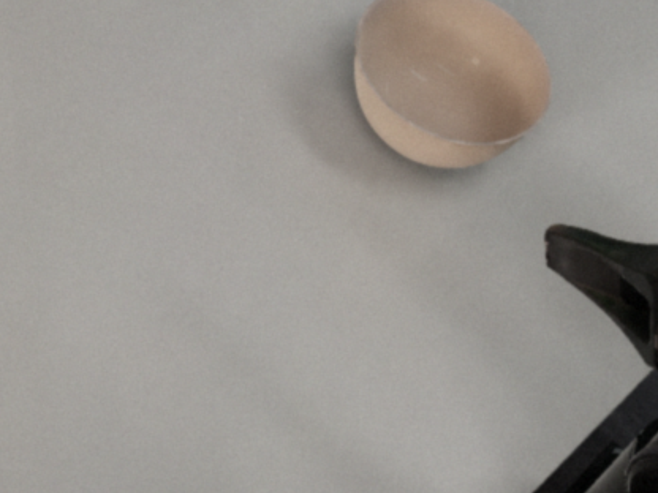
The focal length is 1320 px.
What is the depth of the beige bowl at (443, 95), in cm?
99.2
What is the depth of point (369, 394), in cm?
86.1
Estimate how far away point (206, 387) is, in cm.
83.0
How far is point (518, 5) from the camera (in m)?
1.09
